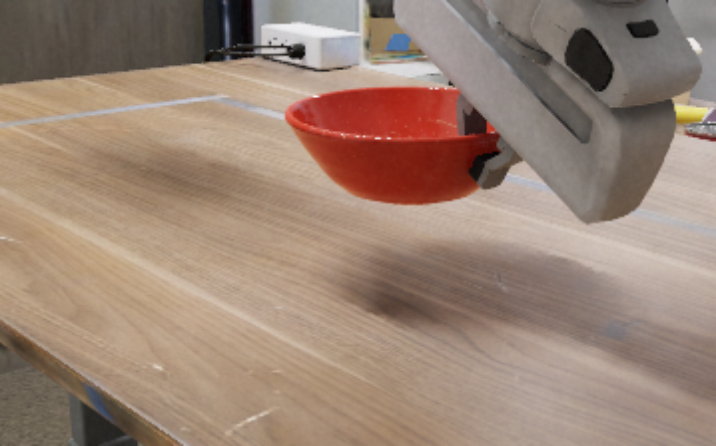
I want to know how far the red bowl @ (403, 130) is from pixel (381, 251). Use centimeters. Roughly is fine. Answer: 9 centimeters
Which is farther out, pixel (381, 251) or pixel (60, 132)? Answer: Pixel (60, 132)
Which of these two is further from the camera: the red bowl @ (403, 130), pixel (250, 72)? Answer: Pixel (250, 72)
Who is nearer to the camera, pixel (42, 144) or pixel (551, 8)? Answer: Pixel (551, 8)
How much farther away does pixel (82, 443) sit than pixel (46, 174) (centimeters)? Roughly is fine. Answer: 54 centimeters
How far off is pixel (551, 8) from pixel (42, 144) (centimeters)? Roughly is fine. Answer: 70 centimeters
